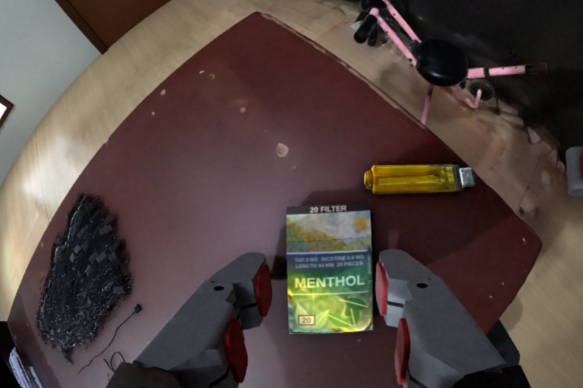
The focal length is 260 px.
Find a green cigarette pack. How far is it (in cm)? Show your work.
Pixel: (316, 285)
Edge pixels: (287, 269), (372, 267)
Size in pixels = sqrt((372 - 287)^2 + (269 - 267)^2) = 85 px
Physical size ≈ 6.0 cm
Depth = focal length * physical size / size in pixels = 260 * 6.0 / 85 = 18.4 cm
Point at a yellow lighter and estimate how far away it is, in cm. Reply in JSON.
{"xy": [434, 175], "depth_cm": 21.0}
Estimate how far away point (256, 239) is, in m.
0.206
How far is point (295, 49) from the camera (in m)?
0.271
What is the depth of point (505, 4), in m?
0.664
